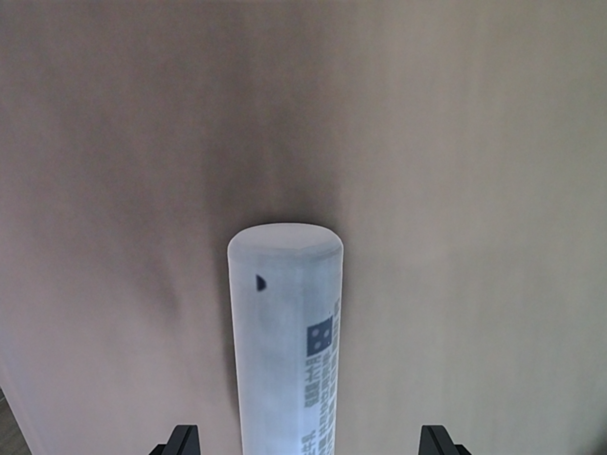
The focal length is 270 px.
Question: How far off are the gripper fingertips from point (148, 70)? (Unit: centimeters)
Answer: I estimate 17.1 cm.

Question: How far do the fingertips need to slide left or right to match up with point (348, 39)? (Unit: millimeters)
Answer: 18 mm right to line up with point (348, 39).

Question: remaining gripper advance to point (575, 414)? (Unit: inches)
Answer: Approx. 2.3 in.

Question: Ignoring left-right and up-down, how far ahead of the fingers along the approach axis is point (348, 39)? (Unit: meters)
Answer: That'd be 0.052 m.

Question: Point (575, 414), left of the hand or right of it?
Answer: Going by the photo, right.

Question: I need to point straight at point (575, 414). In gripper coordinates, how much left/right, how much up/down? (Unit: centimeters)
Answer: You'd move 18.1 cm right and 6.0 cm down.

